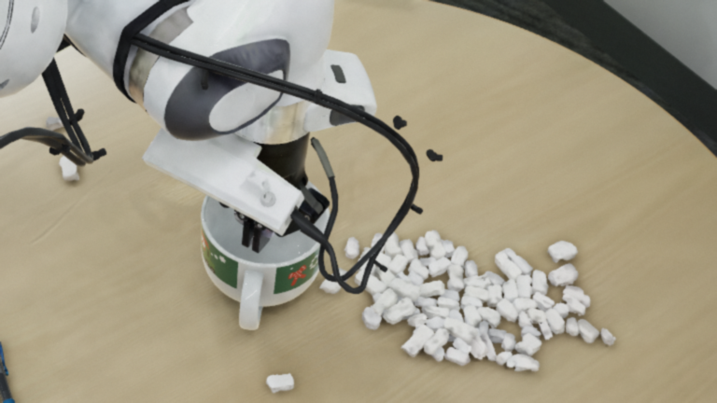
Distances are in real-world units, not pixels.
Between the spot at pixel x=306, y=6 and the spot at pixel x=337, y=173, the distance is 0.43 m.
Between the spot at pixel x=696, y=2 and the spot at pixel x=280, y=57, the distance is 1.57 m.
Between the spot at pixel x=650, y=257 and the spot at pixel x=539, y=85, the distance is 0.25 m.
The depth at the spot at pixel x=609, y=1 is 2.67 m.
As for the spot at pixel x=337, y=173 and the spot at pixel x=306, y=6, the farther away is the spot at pixel x=337, y=173.
